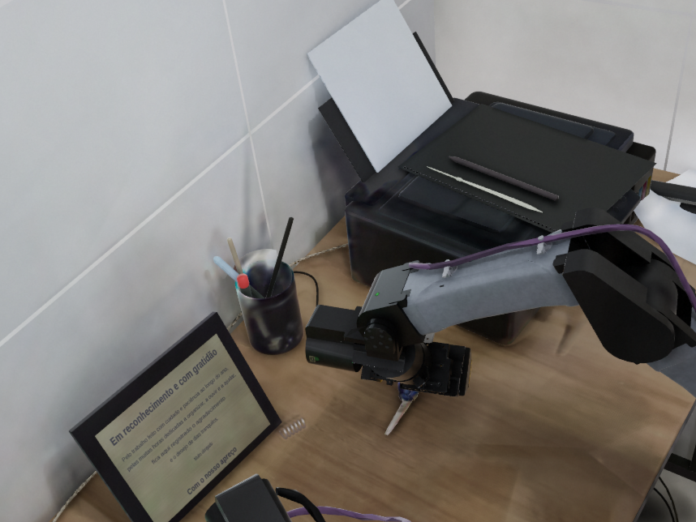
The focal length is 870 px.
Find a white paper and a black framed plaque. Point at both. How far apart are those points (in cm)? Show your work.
White paper: at (378, 55), depth ≈ 134.4 cm
Black framed plaque: at (170, 434), depth ≈ 106.2 cm
Difference in the image plane ≈ 60.2 cm
Depth difference = 134.4 − 106.2 = 28.2 cm
Total distance = √(difference in the image plane² + depth difference²) = √(60.2² + 28.2²) = 66.5 cm
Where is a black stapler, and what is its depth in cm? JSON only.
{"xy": [689, 198], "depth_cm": 133.4}
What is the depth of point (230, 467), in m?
1.112
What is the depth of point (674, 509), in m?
1.772
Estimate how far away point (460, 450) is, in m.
1.090
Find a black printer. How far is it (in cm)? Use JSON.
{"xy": [375, 217], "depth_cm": 124.5}
